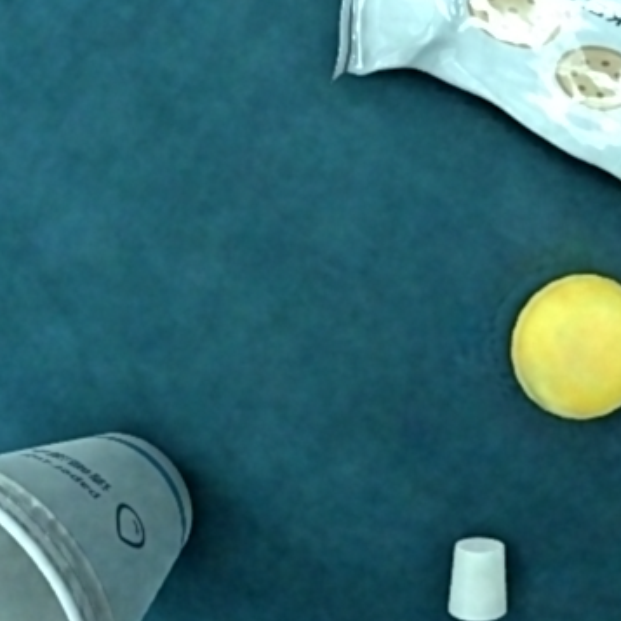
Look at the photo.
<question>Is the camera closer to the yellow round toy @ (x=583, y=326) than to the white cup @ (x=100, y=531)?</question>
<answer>no</answer>
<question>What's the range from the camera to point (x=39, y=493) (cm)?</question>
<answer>~14.7 cm</answer>
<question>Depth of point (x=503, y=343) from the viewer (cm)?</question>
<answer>~20.9 cm</answer>
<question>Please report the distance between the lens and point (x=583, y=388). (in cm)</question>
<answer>~18.6 cm</answer>
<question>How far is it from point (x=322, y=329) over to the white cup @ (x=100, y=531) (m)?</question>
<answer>~0.098 m</answer>
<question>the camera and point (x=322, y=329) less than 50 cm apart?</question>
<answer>yes</answer>
